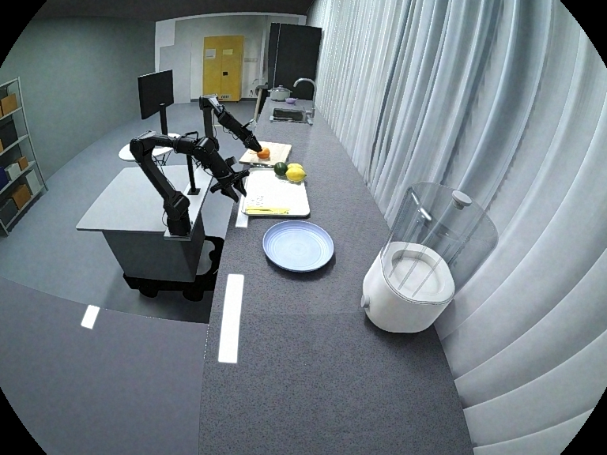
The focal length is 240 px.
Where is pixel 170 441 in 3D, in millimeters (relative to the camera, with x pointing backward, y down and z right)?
(-279, 428, -267)

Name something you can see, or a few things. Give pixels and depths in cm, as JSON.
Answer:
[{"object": "steamer", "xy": [393, 306], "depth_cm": 47.2}, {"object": "light blue plate", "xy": [295, 235], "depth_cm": 79.0}, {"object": "white tray", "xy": [257, 186], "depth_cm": 100.5}]

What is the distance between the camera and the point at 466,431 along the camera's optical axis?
320mm

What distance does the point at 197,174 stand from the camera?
123.6cm

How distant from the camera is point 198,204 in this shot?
103.4 centimetres

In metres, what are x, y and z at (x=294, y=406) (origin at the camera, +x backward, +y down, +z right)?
(-0.392, 0.371, -0.019)

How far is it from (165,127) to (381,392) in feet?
6.928

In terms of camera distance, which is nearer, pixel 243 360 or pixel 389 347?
pixel 243 360

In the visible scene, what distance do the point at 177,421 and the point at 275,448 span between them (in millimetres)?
206

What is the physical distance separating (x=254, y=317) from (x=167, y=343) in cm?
22.8

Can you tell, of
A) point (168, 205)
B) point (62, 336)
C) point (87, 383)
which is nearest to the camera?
point (87, 383)

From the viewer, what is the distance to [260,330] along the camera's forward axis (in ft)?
1.717

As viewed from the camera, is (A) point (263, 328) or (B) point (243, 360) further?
(A) point (263, 328)

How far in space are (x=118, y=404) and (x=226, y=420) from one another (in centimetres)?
25.7

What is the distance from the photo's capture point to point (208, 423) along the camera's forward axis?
1.088 feet

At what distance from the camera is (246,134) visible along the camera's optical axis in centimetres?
100.9

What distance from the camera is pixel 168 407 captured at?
335 millimetres

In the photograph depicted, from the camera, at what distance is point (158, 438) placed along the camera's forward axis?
10.84 inches
